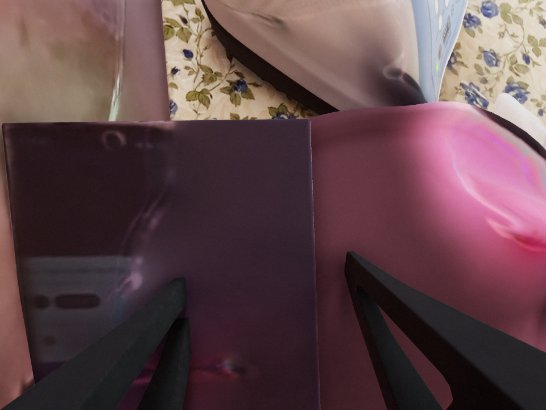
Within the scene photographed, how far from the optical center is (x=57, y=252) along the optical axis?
0.297 ft

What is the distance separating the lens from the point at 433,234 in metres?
0.122

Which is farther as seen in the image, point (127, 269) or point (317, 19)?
point (317, 19)

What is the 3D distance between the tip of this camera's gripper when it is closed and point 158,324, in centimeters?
5.0

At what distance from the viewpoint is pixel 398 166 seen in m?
0.128

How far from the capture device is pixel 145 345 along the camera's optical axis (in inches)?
2.54

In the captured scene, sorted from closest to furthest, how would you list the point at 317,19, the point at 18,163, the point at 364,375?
the point at 18,163 → the point at 364,375 → the point at 317,19

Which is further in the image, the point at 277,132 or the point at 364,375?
the point at 364,375

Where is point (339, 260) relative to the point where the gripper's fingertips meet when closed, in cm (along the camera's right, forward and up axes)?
(3.3, 0.6, 0.2)

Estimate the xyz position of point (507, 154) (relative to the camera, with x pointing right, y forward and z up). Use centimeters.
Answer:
(13.2, 12.6, 2.9)

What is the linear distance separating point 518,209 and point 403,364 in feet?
0.362

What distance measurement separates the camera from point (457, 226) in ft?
0.401

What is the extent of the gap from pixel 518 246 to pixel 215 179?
155 millimetres

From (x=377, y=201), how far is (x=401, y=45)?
10.6 cm

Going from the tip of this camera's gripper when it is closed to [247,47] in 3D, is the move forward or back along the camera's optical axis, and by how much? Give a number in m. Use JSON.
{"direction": "forward", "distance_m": 0.083}

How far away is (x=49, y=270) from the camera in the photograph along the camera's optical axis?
0.091 m

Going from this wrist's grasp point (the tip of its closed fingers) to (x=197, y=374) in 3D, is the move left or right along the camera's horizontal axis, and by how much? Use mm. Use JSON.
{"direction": "left", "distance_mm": 30}

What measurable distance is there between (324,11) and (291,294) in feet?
0.552

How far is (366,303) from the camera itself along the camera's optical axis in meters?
0.094

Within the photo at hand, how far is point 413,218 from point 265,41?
0.524 feet

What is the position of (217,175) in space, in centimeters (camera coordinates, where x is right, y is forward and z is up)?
(-2.1, 9.2, 1.1)

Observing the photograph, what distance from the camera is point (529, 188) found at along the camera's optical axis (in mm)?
123

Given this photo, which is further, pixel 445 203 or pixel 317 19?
pixel 317 19

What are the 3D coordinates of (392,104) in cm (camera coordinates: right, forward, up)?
(9.0, 17.1, 7.5)

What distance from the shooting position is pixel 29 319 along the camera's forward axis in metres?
0.091

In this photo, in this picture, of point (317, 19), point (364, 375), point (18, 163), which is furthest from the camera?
point (317, 19)

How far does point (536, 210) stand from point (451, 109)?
0.231 ft
